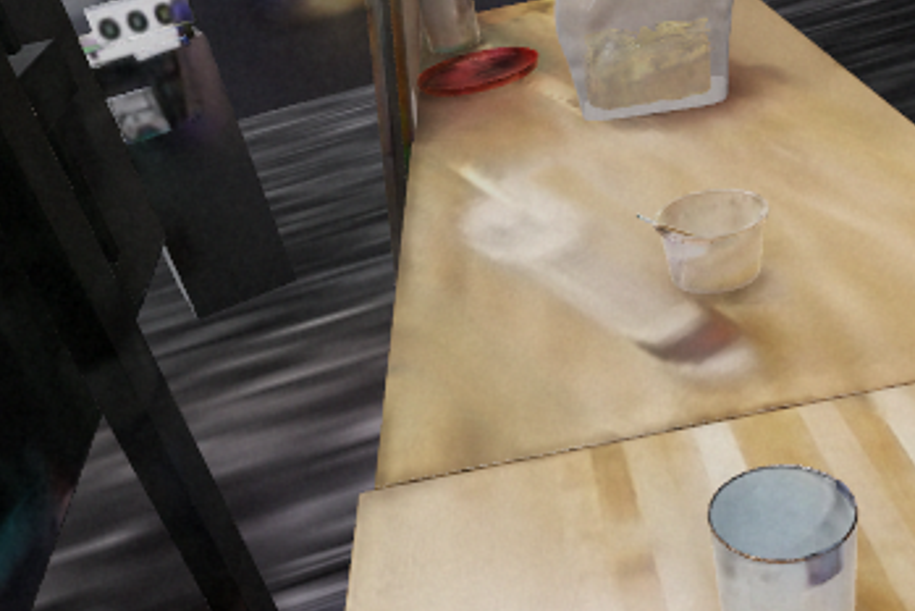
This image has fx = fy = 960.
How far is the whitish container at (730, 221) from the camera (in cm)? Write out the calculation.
Real size ≈ 8.8 cm
Opposite edges: (661, 241), (762, 241)
Apparent size = 762 − 661 = 101 px
Depth = focal length × real size / apparent size = 960 × 8.8 / 101 = 83.6 cm
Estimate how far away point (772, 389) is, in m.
0.73
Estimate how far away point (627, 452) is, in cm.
70.1
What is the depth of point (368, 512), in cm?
70.0
